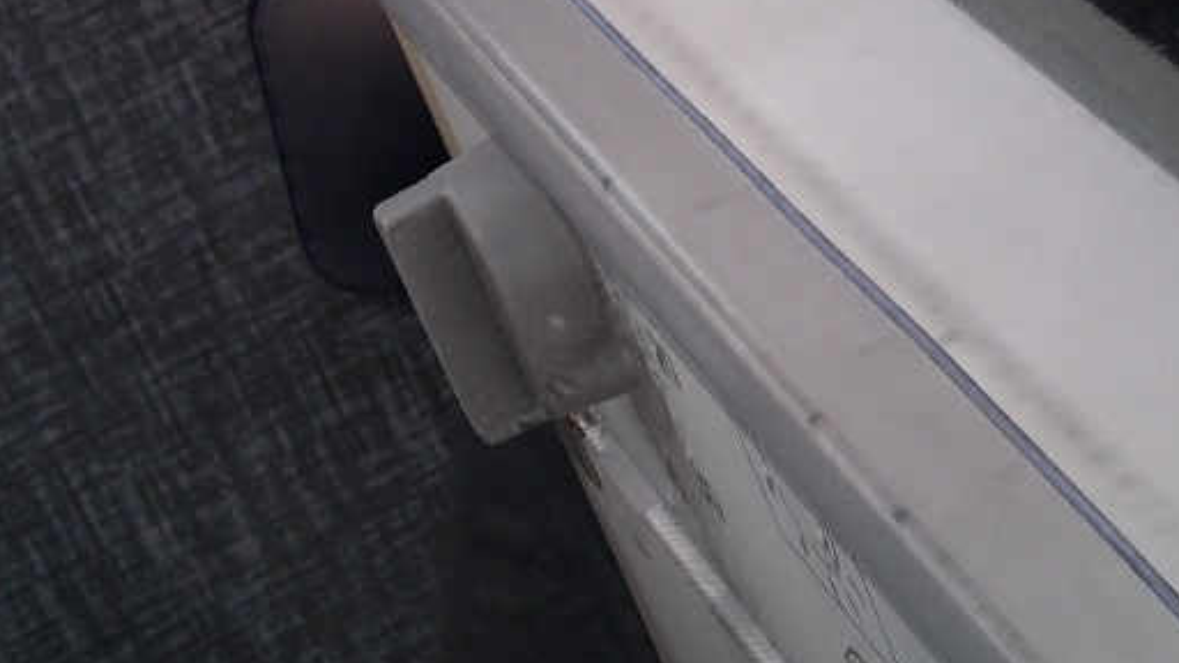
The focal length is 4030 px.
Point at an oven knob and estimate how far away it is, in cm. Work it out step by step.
Pixel: (477, 231)
Edges: (448, 163), (567, 413)
Apparent span = sqrt((567 - 448)**2 + (413 - 163)**2) = 277 px
Real span ~ 3.8 cm
Distance from the camera = focal length * real span / apparent span = 4030 * 3.8 / 277 = 55.3 cm
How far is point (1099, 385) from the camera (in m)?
0.378
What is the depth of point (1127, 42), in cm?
42.2
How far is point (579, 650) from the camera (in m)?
0.806
